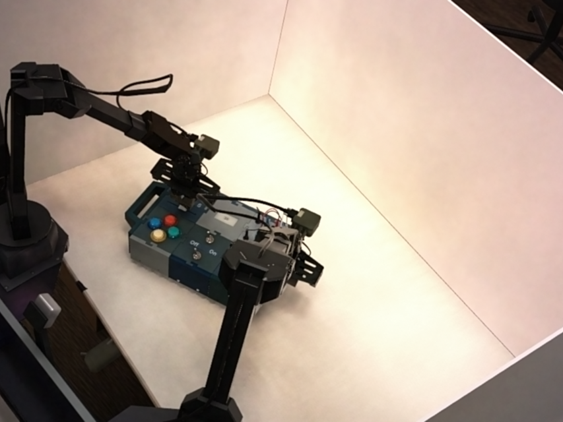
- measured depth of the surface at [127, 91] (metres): 1.42
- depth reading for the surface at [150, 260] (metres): 1.74
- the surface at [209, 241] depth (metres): 1.73
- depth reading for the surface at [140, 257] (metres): 1.75
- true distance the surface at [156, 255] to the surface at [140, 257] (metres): 0.05
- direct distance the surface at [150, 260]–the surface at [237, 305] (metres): 0.61
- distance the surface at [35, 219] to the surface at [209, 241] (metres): 0.37
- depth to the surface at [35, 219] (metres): 1.59
